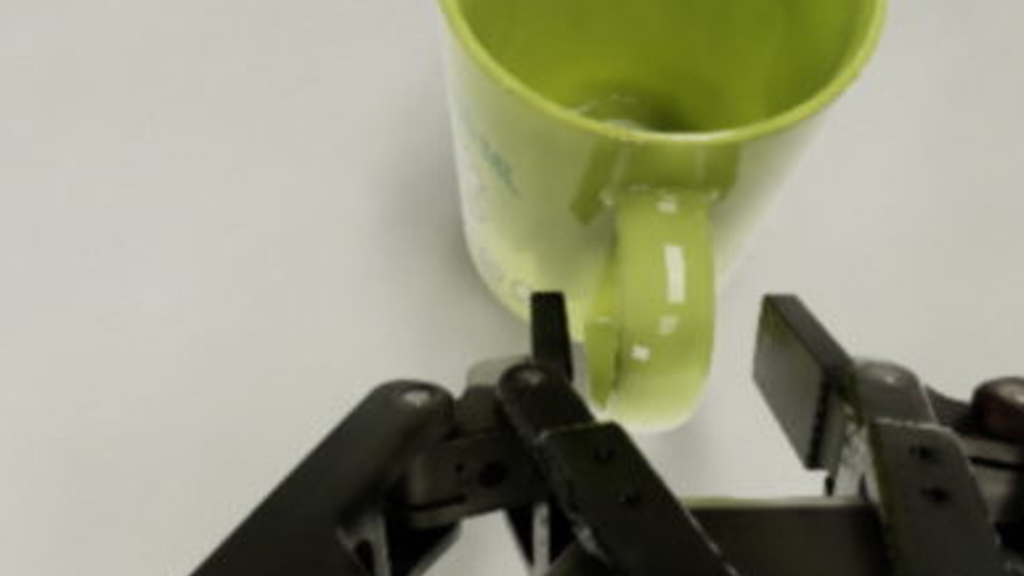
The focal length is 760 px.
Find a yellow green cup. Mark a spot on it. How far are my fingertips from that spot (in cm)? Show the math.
Where the fingertips would meet: pixel (660, 330), depth ≈ 17.2 cm
Yellow green cup: pixel (643, 157), depth ≈ 12.9 cm
Ahead = object depth − fingertip depth = 12.9 − 17.2 = -4.3 cm
Right of the fingertips ≈ -0.9 cm
Down from the fingertips ≈ -2.9 cm
Straight-line distance = √(ahead² + right² + down²) = √((-4.3)² + (-0.9)² + (-2.9)²) = 5.3 cm
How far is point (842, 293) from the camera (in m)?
0.22
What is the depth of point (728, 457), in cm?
20.4
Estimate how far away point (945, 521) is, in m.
0.09
